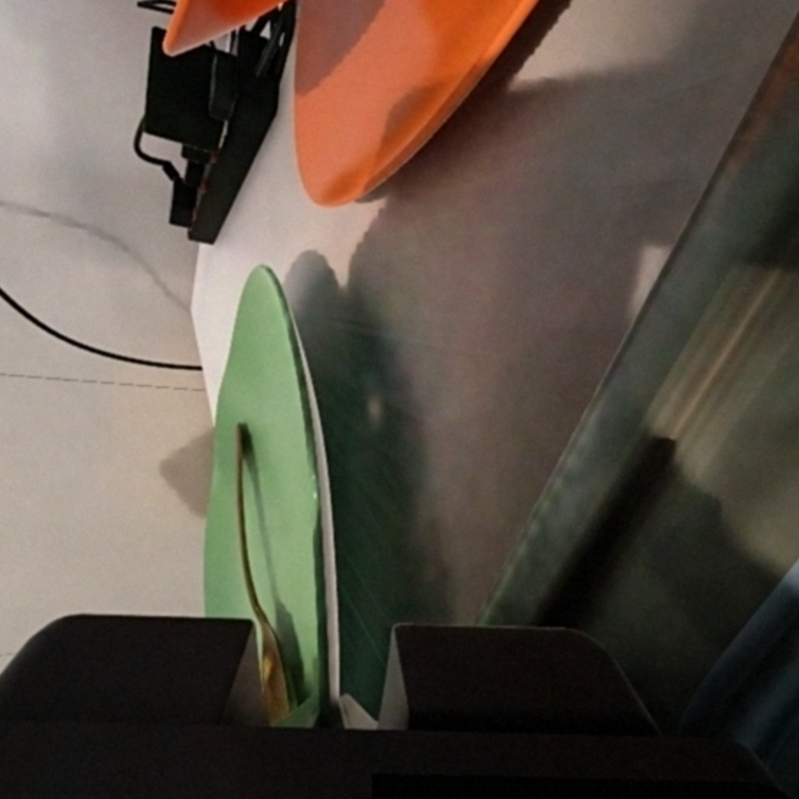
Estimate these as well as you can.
Query: Give the distance from the end effector fingertips to the black power strip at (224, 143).
1: 38 cm
2: 73 cm
Result: 1: 38 cm
Query: Does the TCP fall short of the spoon after 2 cm along its heading?
1: Yes
2: No
Result: 1: Yes
Query: You're trying to reach the spoon. Move left or right?
1: left
2: right
Result: 1: left
Query: If the gripper moves 5 cm in the direction it points, is it still short of point (429, 462), or not?
1: No
2: Yes
Result: 1: No
